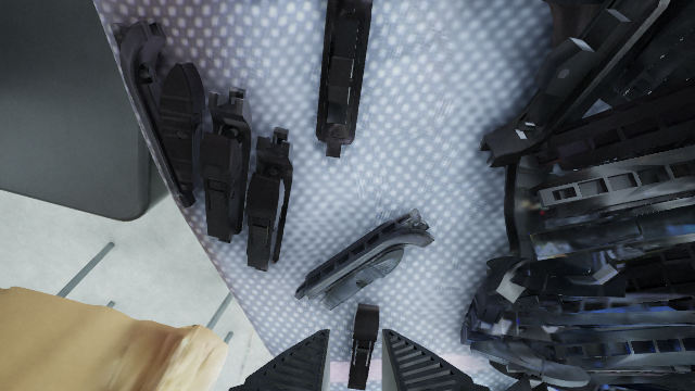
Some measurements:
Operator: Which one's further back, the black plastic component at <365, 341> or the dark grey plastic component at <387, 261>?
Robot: The black plastic component
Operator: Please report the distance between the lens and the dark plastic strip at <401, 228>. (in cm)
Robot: Around 15.5cm
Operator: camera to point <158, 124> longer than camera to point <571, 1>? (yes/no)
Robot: Yes
